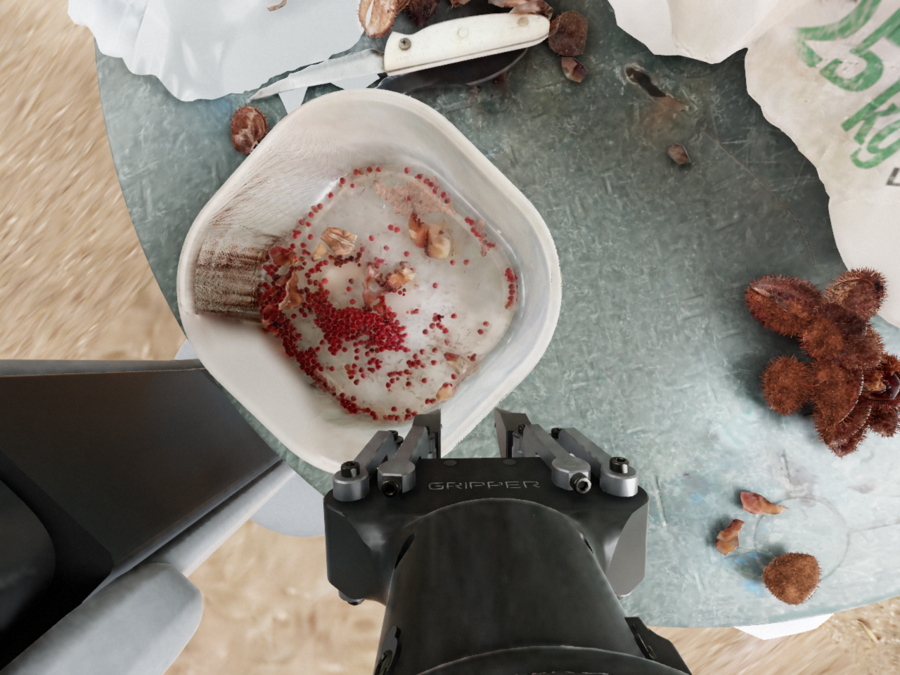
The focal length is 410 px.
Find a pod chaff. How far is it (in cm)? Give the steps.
Pixel: (296, 297)
Edges: (283, 274), (292, 309)
Span in pixels = sqrt((292 - 283)^2 + (309 - 274)^2) = 36 px
Actual span ≈ 2.8 cm
Distance = focal length * actual span / span in pixels = 410 * 2.8 / 36 = 31.9 cm
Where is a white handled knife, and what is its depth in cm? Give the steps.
Pixel: (422, 48)
Edges: (289, 73), (549, 22)
Span in pixels = sqrt((549 - 289)^2 + (73 - 22)^2) = 265 px
Actual span ≈ 19.5 cm
Distance = focal length * actual span / span in pixels = 410 * 19.5 / 265 = 30.2 cm
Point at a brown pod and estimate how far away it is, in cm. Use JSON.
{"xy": [801, 576], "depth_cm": 30.4}
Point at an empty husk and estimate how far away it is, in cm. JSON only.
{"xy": [379, 17], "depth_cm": 31.0}
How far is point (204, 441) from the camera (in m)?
0.395
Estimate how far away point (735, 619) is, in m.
0.335
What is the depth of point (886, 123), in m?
0.263
